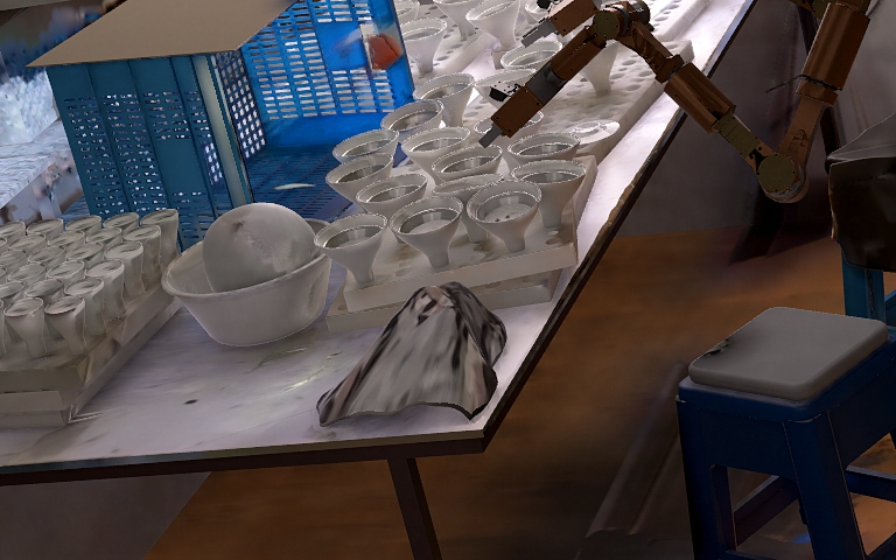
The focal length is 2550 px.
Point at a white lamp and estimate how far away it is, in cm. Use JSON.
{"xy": [415, 39], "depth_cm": 513.7}
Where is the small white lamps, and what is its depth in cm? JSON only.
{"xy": [102, 264], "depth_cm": 404.9}
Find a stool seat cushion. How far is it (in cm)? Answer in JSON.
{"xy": [818, 348], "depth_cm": 419.3}
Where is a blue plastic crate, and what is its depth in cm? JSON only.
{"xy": [173, 49], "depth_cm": 426.0}
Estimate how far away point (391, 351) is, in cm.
374.2
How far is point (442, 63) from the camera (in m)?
5.143
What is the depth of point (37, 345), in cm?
395.3
